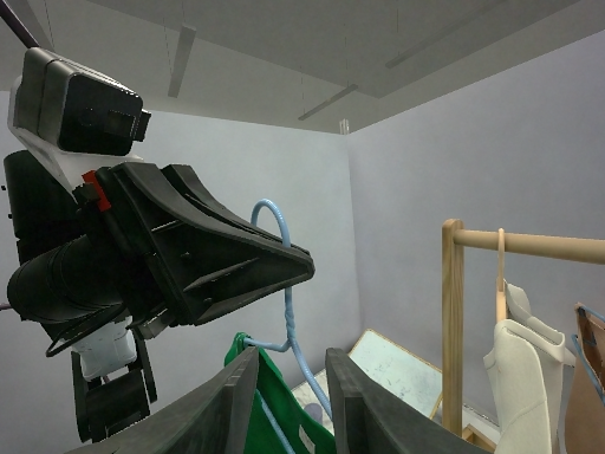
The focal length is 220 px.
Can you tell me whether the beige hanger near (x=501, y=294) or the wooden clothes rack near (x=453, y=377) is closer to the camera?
beige hanger
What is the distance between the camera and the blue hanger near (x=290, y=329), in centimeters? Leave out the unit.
15.0
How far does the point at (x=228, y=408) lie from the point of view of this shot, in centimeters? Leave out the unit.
6.4
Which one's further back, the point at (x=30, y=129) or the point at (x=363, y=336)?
point at (x=363, y=336)
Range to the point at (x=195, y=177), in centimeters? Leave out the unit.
16.4
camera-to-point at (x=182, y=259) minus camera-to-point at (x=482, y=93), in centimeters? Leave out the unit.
-42.2
